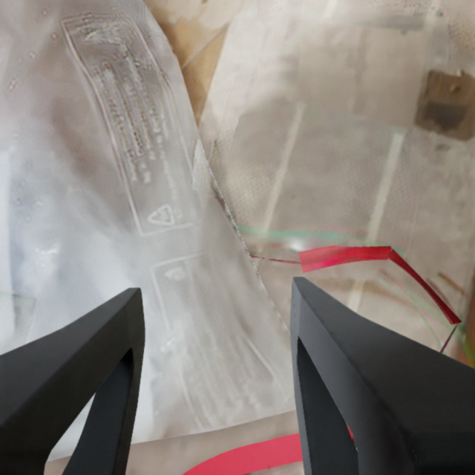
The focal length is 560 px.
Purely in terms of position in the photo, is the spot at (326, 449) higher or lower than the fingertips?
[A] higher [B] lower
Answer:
[B]
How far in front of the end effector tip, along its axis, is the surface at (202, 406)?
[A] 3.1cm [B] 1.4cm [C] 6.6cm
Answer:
[C]
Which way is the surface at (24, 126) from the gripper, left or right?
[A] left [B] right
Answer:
[A]
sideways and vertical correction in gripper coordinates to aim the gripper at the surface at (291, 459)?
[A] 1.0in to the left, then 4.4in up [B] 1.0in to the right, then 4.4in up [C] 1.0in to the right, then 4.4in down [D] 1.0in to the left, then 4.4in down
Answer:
[C]
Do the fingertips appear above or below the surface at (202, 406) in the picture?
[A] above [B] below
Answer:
[A]
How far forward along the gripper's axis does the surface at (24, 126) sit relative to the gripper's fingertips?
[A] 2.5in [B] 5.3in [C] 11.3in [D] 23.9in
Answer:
[B]
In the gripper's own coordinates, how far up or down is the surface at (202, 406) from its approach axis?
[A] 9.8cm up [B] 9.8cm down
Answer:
[B]
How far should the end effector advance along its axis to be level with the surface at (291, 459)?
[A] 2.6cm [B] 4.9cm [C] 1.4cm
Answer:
[B]
